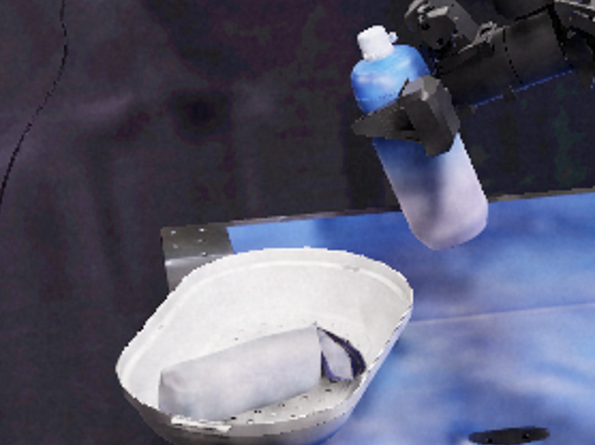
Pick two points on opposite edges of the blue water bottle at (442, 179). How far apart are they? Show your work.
Physical size ≈ 7.4 cm
Opposite edges: (398, 199), (472, 166)
Size in the image = √((472 − 398)² + (199 − 166)²) = 81 px
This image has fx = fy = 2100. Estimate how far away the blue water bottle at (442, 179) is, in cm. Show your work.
Depth = focal length × physical size / size in the image = 2100 × 7.4 / 81 = 191.9 cm
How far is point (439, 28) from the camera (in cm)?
180.8
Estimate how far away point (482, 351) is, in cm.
190.1
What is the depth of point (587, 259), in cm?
205.3
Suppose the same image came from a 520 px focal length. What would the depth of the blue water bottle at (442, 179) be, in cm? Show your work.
Depth = focal length × physical size / size in the image = 520 × 7.4 / 81 = 47.5 cm
